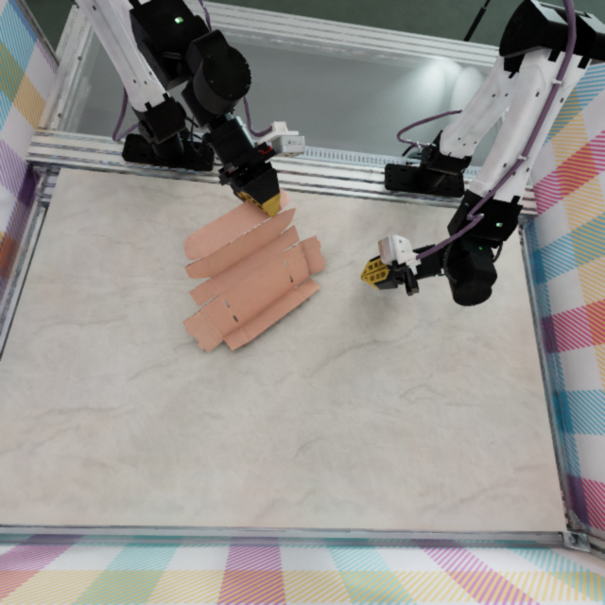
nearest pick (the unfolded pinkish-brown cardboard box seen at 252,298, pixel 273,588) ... pixel 273,588
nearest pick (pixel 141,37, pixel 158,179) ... pixel 141,37
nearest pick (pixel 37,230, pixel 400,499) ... pixel 400,499
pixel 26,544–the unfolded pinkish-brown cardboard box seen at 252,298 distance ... 22.1 inches
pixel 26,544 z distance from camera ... 22.3 inches
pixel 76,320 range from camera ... 26.4 inches
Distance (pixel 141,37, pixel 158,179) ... 15.3 inches
